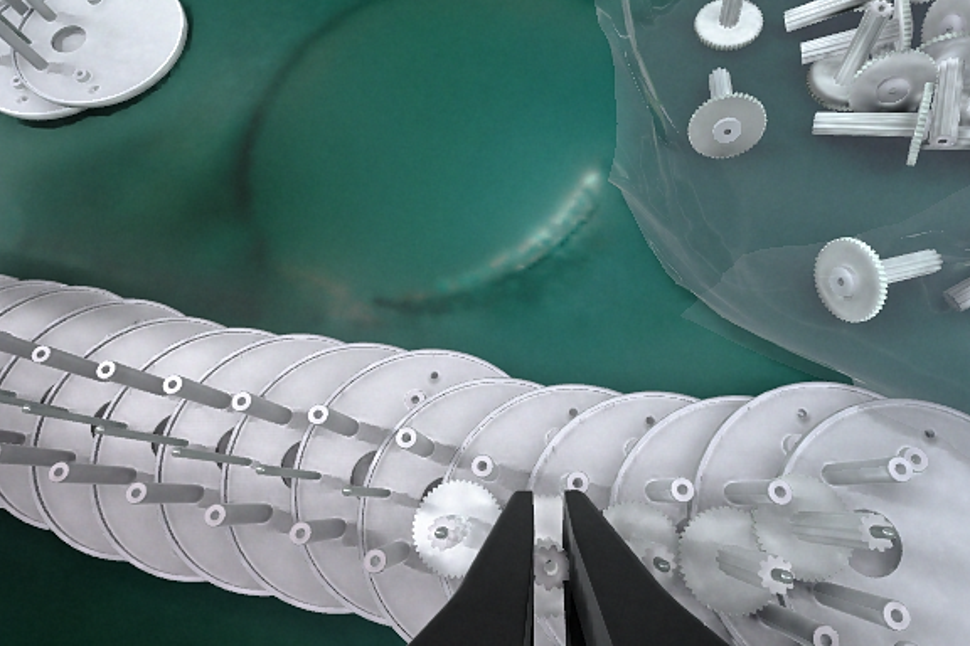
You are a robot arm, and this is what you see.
Operator: Tell me the along-axis distance from the gripper's tips to the fitted gear at <723, 549>.
Robot: 1.6 centimeters.
Operator: If the end effector should aim straight at the fitted gear at <723, 549>, what in-plane move is needed?
Robot: Right: 3.7 centimeters, down: 2.2 centimeters.
Operator: What horizontal-and-vertical displacement aligns the gripper with the upright gear at <740, 29>?
Robot: Right: 6.4 centimeters, up: 8.6 centimeters.
Operator: Are the gripper and the disc at <654, 476> aligned to within 4 centimeters? (yes/no)
Robot: Yes.
Operator: how far in front of the tool tip is the upright gear at <740, 29>, along the approach
Robot: 12.2 centimeters.
Operator: Where along the depth axis is the disc at <654, 476>, counting from the camera?
Robot: 12.6 centimeters.
